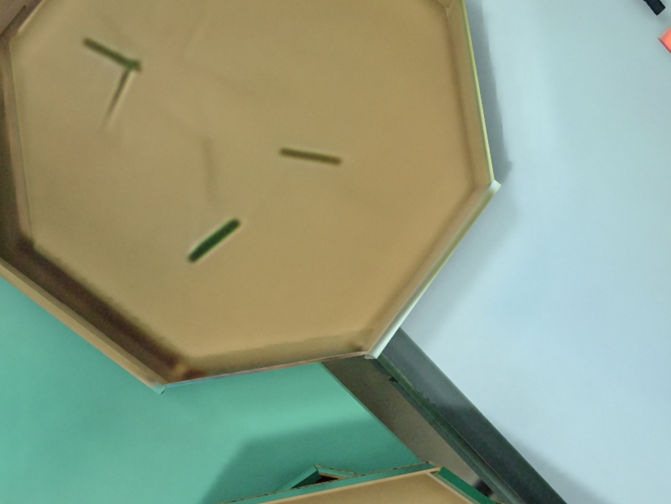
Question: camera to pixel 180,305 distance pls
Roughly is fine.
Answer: Roughly 62 centimeters

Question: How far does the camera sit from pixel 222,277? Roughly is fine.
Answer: Roughly 62 centimeters

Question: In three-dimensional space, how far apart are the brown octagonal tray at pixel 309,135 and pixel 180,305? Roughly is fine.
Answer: Roughly 13 centimeters

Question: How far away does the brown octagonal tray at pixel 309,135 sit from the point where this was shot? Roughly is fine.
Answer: Roughly 64 centimeters

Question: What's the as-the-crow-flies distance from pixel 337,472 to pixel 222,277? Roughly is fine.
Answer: Roughly 14 centimeters

